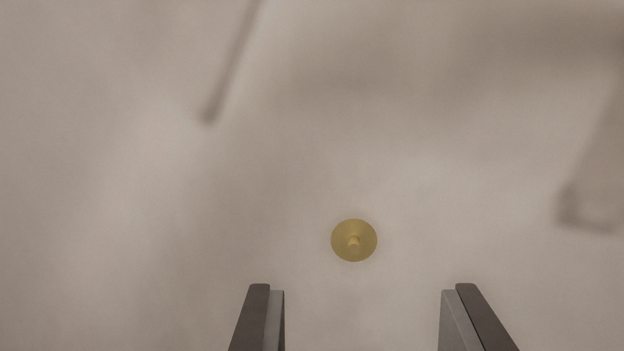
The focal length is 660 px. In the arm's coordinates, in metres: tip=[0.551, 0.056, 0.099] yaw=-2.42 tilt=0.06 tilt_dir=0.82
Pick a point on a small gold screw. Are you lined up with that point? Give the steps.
Small gold screw: at (363, 243)
Where the gripper would land: (359, 263)
Error right in the picture: about 0.001 m
Error up in the picture: about 0.007 m
Picture right, in the arm's axes = (cos(yaw), sin(yaw)) = (cos(-2.42), sin(-2.42)) = (-0.751, -0.661)
Picture up, in the arm's axes = (-sin(yaw), cos(yaw)) = (0.661, -0.751)
Move = error right * picture right + error up * picture up = 0.001 * (-0.751, -0.661) + 0.007 * (0.661, -0.751) = (0.004, -0.006) m
New position = tip + move = (0.551, 0.056) + (0.004, -0.006) = (0.555, 0.050) m
Distance to move = sqrt(0.004^2 + (-0.006)^2) = 0.007 m
Lined up (within 0.02 m)? 0.007 < 0.02, so yes
